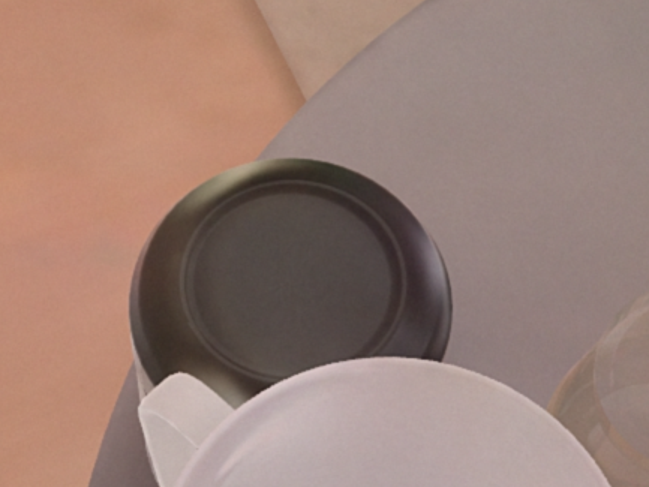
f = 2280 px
Question: Give me the depth of the surface at (406,280).
Answer: Its depth is about 75.4 centimeters.

Question: Is the surface at (381,289) less than 110 centimeters away from where the picture was taken? Write 1 for yes and 0 for no.
Answer: 1

Question: Tell me if the surface at (167,286) is beyond 160 centimeters from the camera. Write 1 for yes and 0 for no.
Answer: 0

Question: What is the depth value of the surface at (219,239)?
Answer: 76.0 centimeters, roughly.

Question: Find the depth of the surface at (275,300).
Answer: The camera is 75.1 centimeters from the surface at (275,300).

Question: Could you estimate how far the surface at (236,273) is from the camera?
Answer: Somewhere near 75.5 centimeters.

Question: Can you measure the surface at (236,273) to the surface at (381,289)?
Answer: Just about 4.8 centimeters.

